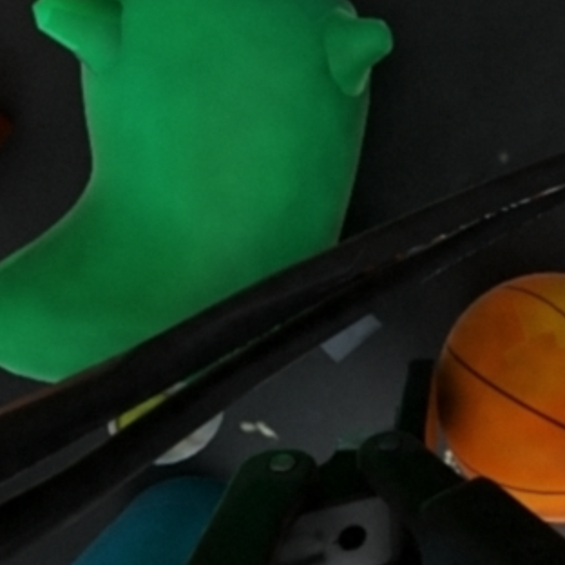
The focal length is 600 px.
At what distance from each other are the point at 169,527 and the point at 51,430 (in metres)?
0.157

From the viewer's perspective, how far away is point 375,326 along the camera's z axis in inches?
7.62

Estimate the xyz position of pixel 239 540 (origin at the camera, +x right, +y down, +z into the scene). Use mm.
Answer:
(-4, 37, 97)

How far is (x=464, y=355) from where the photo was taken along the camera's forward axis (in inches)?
5.58

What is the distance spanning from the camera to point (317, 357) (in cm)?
20.2

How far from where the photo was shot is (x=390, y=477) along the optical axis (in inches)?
4.12

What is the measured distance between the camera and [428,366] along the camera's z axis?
14.6 cm

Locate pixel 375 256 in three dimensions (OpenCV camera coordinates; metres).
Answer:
(0.010, -0.003, 0.062)

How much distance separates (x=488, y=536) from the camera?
3.19 inches

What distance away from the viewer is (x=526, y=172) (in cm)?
6.2

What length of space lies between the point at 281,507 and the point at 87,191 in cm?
8.6

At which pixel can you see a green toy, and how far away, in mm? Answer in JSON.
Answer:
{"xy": [158, 236], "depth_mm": 137}

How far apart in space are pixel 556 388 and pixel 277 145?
79 millimetres

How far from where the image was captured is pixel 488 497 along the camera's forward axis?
88 mm
